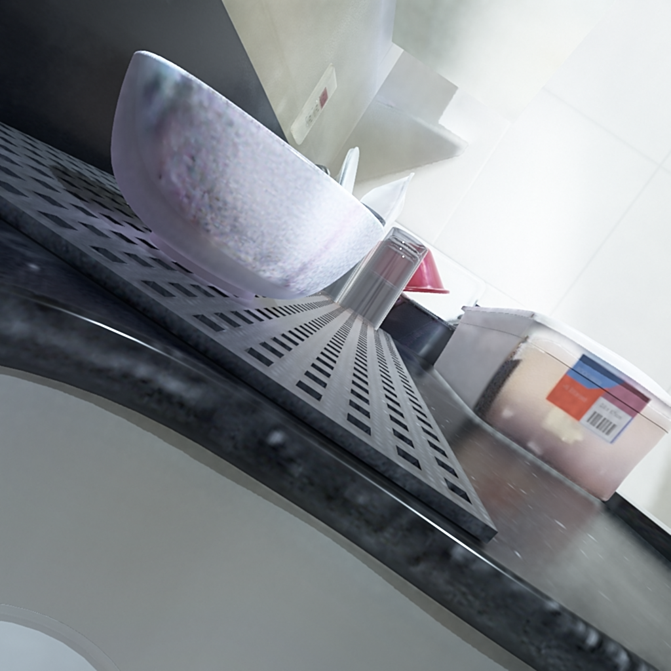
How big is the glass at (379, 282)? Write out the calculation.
True size ≈ 12.5 cm
Opposite edges: (356, 318), (411, 235)
Size in the image = √((411 − 356)² + (318 − 235)²) = 100 px
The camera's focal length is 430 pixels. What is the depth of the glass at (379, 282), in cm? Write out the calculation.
Distance = focal length × true size / size in the image = 430 × 12.5 / 100 = 53.8 cm
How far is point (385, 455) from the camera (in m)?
0.117
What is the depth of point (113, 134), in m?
0.165
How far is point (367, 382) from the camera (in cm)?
20.6
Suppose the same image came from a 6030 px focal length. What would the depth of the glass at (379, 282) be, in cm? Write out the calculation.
Distance = focal length × true size / size in the image = 6030 × 12.5 / 100 = 753.8 cm
